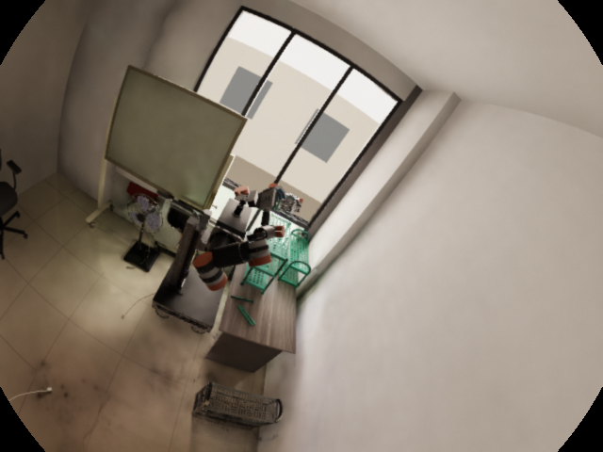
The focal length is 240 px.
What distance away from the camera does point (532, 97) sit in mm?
566

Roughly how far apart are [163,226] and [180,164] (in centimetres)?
81.9

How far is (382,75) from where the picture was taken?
1.626m

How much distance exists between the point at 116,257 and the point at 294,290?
1.941 metres

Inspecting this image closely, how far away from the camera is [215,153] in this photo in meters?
1.754

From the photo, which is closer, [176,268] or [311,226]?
[176,268]

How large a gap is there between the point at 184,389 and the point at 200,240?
130.2cm

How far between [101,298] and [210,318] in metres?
1.121

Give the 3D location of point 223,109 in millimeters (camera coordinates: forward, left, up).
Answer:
(1566, 588, 881)

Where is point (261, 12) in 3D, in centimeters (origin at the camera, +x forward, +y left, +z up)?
(136.6, 33.3, 177.3)

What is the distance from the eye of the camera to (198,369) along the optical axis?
5.524 feet

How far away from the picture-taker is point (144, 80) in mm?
1388

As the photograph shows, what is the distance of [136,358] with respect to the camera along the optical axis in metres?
1.409

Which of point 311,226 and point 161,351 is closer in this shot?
point 161,351

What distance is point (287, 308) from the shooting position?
190.5cm

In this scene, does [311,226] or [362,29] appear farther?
[311,226]

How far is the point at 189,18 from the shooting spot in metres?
1.320

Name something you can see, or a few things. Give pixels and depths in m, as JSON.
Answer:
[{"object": "stand fan", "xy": [140, 253], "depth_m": 2.146}, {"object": "grey shoe rack", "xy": [216, 410], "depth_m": 1.141}]
